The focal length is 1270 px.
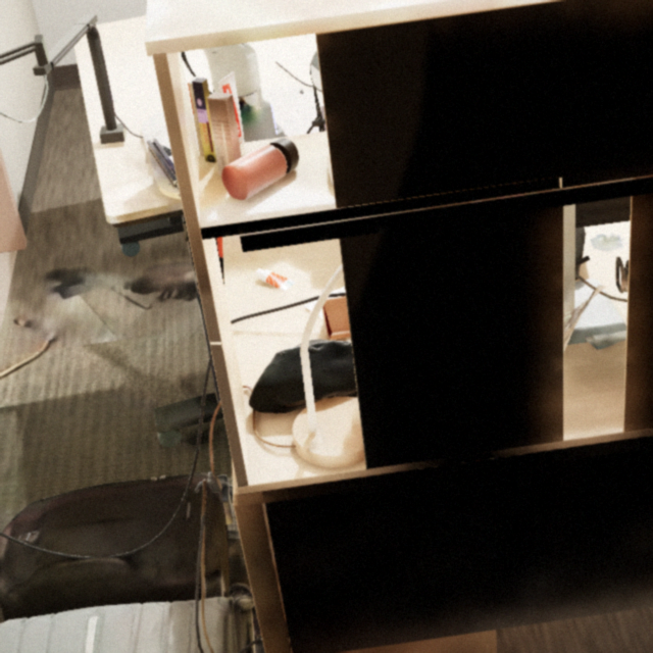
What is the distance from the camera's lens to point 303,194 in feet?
5.795

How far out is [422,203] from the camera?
173.1cm

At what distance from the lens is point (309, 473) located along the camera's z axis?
200.0cm

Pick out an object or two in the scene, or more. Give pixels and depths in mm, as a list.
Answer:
- white desk lamp [317, 430]: 2046 mm
- pink bottle [284, 151]: 1799 mm

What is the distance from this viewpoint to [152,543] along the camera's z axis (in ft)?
8.591

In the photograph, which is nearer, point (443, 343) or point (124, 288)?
point (443, 343)

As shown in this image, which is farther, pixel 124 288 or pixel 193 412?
pixel 124 288

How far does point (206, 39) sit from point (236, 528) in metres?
1.695

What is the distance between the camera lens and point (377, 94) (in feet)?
5.362

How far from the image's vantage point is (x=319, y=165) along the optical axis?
1830mm

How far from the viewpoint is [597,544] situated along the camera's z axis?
2.165m

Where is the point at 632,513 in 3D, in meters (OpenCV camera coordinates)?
(0.512, 0.314, 2.131)

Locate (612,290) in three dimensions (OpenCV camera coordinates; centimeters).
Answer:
(52.9, -6.7, 235.1)

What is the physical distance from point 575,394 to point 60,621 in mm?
1169

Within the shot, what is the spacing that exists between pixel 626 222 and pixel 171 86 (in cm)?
122.9

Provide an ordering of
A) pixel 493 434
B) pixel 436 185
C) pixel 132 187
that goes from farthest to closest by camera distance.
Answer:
pixel 132 187 > pixel 493 434 > pixel 436 185

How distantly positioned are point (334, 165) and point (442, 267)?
228mm

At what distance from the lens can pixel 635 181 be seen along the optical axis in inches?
68.56
